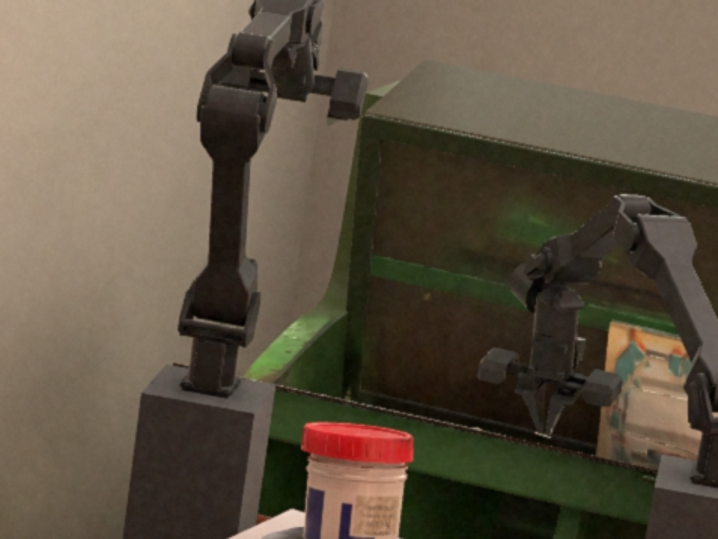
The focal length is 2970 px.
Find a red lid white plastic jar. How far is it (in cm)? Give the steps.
Pixel: (354, 500)
Edges: (305, 499), (400, 508)
Apparent span = sqrt((400 - 305)^2 + (508 - 499)^2) = 95 px
Real span: about 10.6 cm
Distance from the camera = focal length * real span / apparent span = 2970 * 10.6 / 95 = 331.4 cm
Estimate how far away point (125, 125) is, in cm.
529.0
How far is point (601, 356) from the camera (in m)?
4.425
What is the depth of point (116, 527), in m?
5.705
